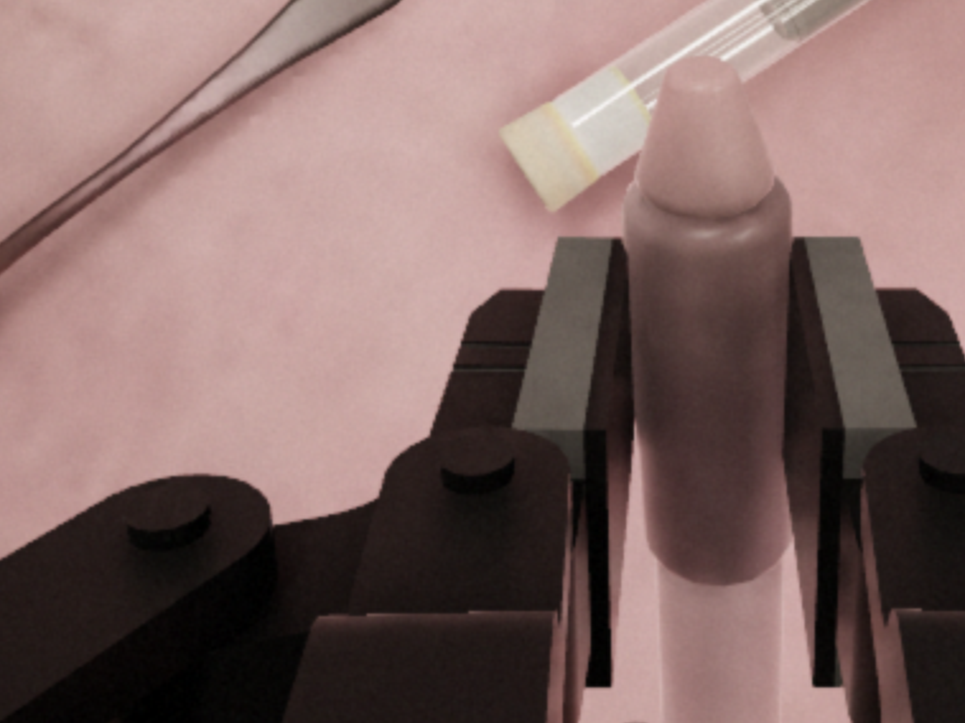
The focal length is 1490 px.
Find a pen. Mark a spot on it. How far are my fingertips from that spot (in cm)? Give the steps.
Where the fingertips would meet: pixel (708, 365), depth: about 13.5 cm
Pen: pixel (686, 227), depth: about 12.6 cm
Ahead = object depth - fingertip depth = 12.6 - 13.5 = -0.9 cm
Right of the fingertips: about -0.2 cm
Down from the fingertips: about -1.3 cm
Distance = sqrt(ahead^2 + right^2 + down^2) = sqrt((-0.9)^2 + (-0.2)^2 + (-1.3)^2) = 1.6 cm
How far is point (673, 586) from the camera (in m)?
0.149
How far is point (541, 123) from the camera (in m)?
0.313
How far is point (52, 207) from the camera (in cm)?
31.5
